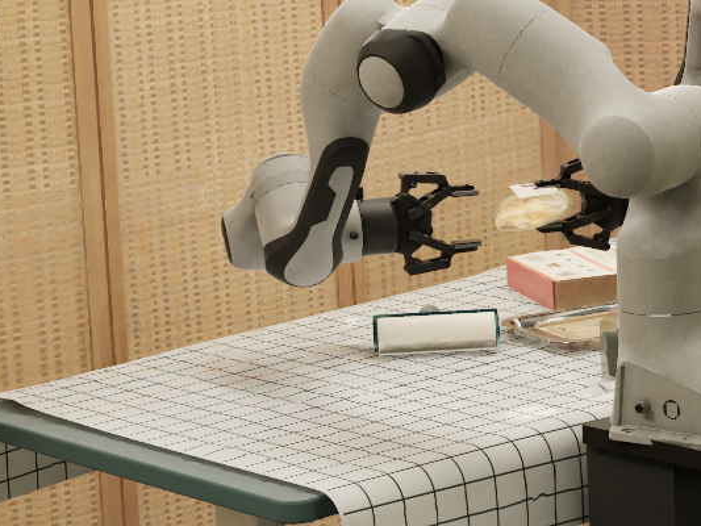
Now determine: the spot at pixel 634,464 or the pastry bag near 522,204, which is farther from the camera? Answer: Probably the pastry bag near 522,204.
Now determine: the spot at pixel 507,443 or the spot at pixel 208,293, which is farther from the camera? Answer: Probably the spot at pixel 208,293.
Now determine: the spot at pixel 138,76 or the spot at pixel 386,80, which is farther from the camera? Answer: Probably the spot at pixel 138,76.
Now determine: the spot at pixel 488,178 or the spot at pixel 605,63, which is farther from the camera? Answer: Probably the spot at pixel 488,178.
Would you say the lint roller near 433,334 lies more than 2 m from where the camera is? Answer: yes
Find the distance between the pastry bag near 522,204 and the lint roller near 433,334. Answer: It comes to 0.22 m.
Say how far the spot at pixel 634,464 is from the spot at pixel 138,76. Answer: It comes to 1.22 m.
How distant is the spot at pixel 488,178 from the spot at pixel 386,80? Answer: 1.47 m or so.
